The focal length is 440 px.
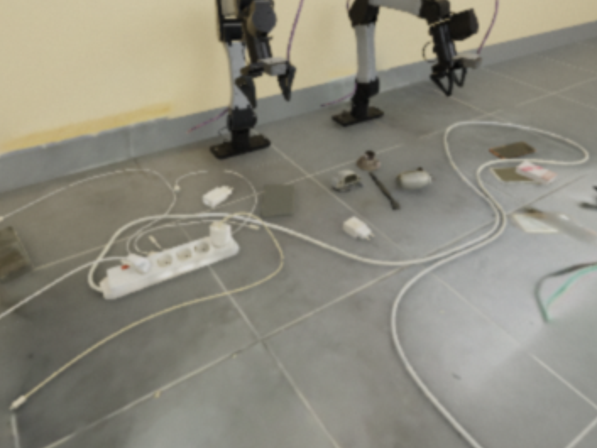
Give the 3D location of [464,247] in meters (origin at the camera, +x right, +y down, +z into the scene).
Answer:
(0.417, 0.057, 1.146)

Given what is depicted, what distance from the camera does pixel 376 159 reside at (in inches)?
56.20

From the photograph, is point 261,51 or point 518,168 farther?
point 518,168

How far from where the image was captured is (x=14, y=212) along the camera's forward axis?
45.51 inches

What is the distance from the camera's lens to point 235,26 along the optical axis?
1227 millimetres

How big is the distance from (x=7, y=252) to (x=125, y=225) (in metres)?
0.274

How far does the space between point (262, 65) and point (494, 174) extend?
0.840 m

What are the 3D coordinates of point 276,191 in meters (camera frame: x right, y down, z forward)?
(-0.068, -0.097, 1.279)

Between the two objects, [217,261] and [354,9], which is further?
[354,9]

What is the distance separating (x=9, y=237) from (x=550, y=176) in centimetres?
153.1

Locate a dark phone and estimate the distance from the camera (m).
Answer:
[9, 266], 0.976 m

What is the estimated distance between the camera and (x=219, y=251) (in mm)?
1041

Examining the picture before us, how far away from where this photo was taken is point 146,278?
96.3 centimetres

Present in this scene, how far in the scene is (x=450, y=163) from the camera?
4.825 ft

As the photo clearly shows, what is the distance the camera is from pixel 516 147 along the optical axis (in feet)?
5.126

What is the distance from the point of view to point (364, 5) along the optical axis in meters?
1.391

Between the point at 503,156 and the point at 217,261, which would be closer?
the point at 217,261

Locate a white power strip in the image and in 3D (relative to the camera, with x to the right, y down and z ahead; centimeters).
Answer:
(191, 256), at (-25.2, 7.3, 101.9)

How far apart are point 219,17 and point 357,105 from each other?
619 millimetres
